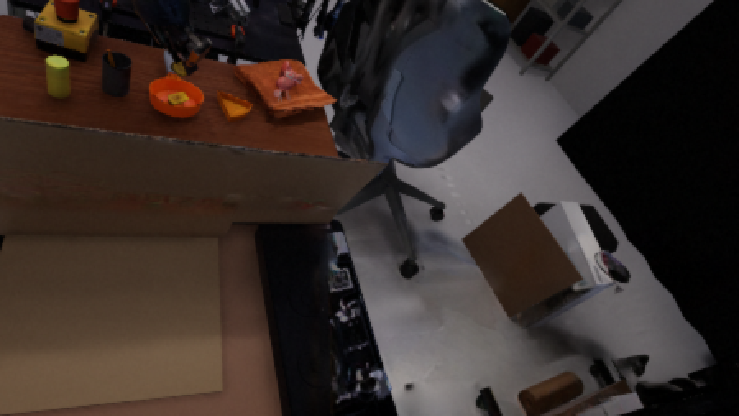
1. Please give distance of the orange pan near (161,89) from the emergency stop box near (78,41). Roughly is fine.
approximately 6 in
2. The long black box near (311,336) and the orange towel near (261,91): which one is nearer to the camera?
the long black box
3. depth from camera for the dark gray cylindrical container near (117,76)
Roughly is fine.
approximately 28 in
4. Which is farther away in this picture, the brown cardboard near (145,209) or the spot at pixel (386,135)?
the spot at pixel (386,135)
5. Not the pixel distance, the real one: how far is the yellow cylinder near (53,73) from the orange towel near (261,91)? Roughly is fine.
approximately 14 in
6. How far is the yellow cylinder near (53,73) from me, looking through this camera? Roughly is fine.
approximately 26 in
7. Could you estimate how far the emergency stop box near (78,41) is from the camera? Roughly is fine.
approximately 28 in
